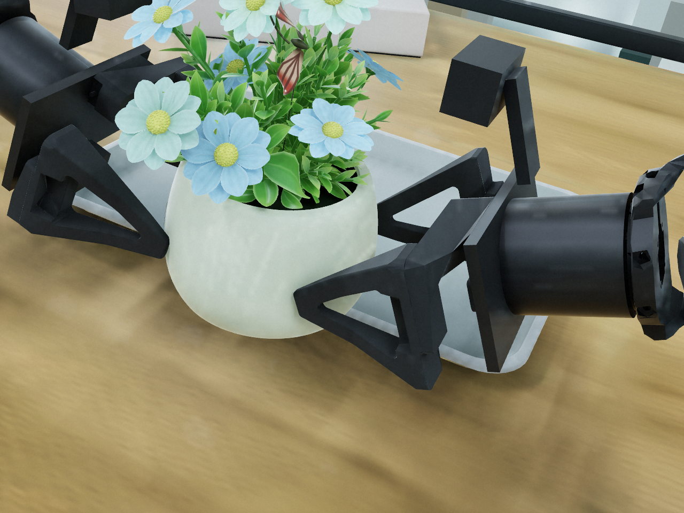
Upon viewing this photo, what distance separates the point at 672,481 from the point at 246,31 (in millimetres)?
341

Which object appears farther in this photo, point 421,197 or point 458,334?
point 458,334

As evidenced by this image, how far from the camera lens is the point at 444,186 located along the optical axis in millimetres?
418

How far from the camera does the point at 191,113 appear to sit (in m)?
0.299

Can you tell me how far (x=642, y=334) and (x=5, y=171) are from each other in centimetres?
43.6

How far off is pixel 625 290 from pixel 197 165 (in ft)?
0.618

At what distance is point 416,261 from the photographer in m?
0.315

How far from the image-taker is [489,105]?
31.3cm

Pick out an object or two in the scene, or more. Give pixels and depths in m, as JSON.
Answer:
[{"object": "potted plant", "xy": [253, 170], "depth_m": 0.308}]

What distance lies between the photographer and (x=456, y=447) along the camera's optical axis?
0.433 meters

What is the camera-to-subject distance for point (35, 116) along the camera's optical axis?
1.291 ft

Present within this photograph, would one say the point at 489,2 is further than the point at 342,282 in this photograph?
Yes

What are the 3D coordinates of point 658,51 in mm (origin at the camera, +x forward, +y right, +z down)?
(1159, 489, -318)

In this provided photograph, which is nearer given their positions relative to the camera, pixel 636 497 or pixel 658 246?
pixel 658 246

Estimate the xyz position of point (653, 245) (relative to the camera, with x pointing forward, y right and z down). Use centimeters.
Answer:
(30.9, 12.8, -0.5)

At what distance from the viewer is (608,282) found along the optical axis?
32.0cm

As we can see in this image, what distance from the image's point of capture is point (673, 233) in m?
0.670

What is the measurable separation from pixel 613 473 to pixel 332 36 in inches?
26.98
